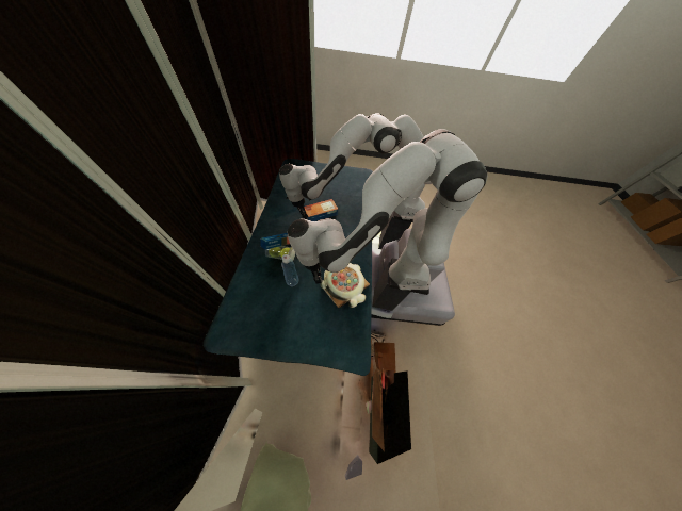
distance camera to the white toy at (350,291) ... 37.7 inches
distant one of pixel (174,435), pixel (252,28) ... Pixel (252,28)
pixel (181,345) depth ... 30.9 inches
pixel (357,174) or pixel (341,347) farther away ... Pixel (357,174)
